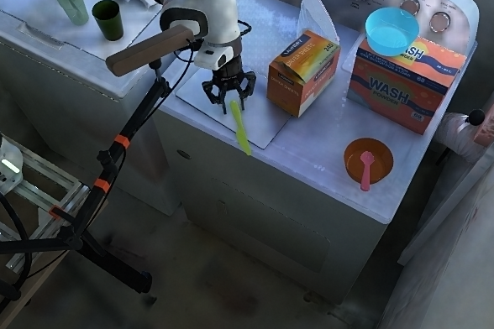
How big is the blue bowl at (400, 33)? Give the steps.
Actual span ≈ 11.8 cm
Opposite edges: (366, 31), (419, 31)
Span in pixels = 419 - 366 = 53 px
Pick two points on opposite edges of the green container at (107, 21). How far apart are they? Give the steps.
Actual span ≈ 7.2 cm
Opposite edges: (98, 25), (120, 14)
Span in pixels = sqrt((120 - 98)^2 + (25 - 14)^2) = 25 px
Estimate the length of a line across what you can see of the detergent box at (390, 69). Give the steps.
Actual span ≈ 22.6 cm
Opposite edges: (356, 52), (445, 97)
Span in pixels = sqrt((445 - 356)^2 + (97 - 52)^2) = 100 px
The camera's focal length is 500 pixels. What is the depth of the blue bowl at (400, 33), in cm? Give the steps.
Depth = focal length * actual span / span in pixels = 500 * 11.8 / 53 = 111.3 cm
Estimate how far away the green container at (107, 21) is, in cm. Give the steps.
Depth = focal length * actual span / span in pixels = 500 * 7.2 / 25 = 144.0 cm
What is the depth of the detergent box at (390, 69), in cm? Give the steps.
Depth = focal length * actual span / span in pixels = 500 * 22.6 / 100 = 113.0 cm
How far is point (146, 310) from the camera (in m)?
2.00
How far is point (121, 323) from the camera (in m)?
1.98
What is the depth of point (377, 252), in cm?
209.3
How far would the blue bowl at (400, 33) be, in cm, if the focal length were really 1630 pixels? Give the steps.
Depth = focal length * actual span / span in pixels = 1630 * 11.8 / 53 = 362.9 cm
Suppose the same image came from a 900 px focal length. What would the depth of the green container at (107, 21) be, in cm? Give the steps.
Depth = focal length * actual span / span in pixels = 900 * 7.2 / 25 = 259.2 cm
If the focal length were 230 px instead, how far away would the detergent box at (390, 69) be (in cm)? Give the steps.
Depth = focal length * actual span / span in pixels = 230 * 22.6 / 100 = 52.0 cm
